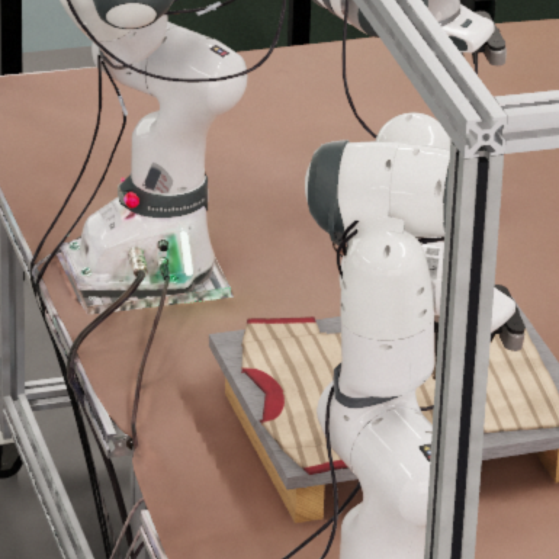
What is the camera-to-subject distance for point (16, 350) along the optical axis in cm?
567.2

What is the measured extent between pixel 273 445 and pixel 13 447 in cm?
143.3

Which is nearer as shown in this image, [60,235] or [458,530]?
[458,530]

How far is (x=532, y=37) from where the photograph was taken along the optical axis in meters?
5.716

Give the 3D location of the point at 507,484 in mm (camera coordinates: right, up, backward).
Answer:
(315, -283, -4513)

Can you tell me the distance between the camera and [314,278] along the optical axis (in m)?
4.980

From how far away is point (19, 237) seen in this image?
16.615 ft

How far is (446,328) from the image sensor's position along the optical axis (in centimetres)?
309.3

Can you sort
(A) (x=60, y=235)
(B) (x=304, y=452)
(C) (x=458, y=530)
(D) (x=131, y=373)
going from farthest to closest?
(A) (x=60, y=235)
(D) (x=131, y=373)
(B) (x=304, y=452)
(C) (x=458, y=530)

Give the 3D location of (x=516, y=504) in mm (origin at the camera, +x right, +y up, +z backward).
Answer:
(324, -308, -4471)

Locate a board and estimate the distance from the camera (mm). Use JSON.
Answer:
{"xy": [291, 475], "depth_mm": 4354}

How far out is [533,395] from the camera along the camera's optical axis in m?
4.532

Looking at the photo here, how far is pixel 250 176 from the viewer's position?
525.0 cm

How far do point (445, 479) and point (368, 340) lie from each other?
670 mm

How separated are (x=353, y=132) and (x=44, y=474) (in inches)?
30.83

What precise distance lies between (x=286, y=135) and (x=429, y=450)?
158.0 centimetres

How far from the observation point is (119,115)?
541.6cm

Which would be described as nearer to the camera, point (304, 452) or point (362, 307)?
point (362, 307)
